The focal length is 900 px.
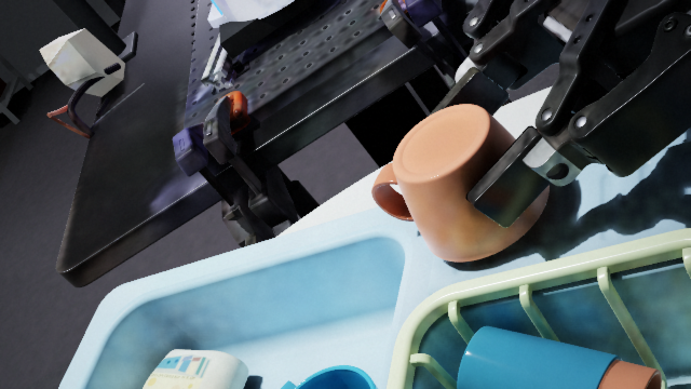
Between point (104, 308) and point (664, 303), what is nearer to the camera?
point (664, 303)

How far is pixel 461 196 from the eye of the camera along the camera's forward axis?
352mm

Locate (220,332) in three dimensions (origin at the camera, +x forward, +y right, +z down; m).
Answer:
(0.520, -0.072, 0.080)

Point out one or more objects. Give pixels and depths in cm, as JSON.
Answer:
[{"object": "small cream box", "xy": [77, 57], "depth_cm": 103.8}, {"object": "yellow green dish rack", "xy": [658, 247], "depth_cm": 31.9}]

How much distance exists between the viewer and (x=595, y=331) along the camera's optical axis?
1.160 ft

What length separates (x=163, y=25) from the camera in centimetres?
117.4

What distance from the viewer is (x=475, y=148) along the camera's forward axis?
1.144 ft

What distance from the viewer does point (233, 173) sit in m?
0.793

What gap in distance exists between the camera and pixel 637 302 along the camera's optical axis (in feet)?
1.105

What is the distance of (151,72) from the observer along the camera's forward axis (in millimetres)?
1073

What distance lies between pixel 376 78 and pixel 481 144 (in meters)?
0.417

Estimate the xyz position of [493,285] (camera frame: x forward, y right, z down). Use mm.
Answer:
(352, 58, 36)

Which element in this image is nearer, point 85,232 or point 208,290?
point 208,290

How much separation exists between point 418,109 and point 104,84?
382 mm

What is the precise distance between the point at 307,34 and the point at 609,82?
1.807 feet

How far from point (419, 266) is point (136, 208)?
496 millimetres

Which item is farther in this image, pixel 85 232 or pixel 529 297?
pixel 85 232

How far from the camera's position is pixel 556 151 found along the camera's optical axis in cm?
32.5
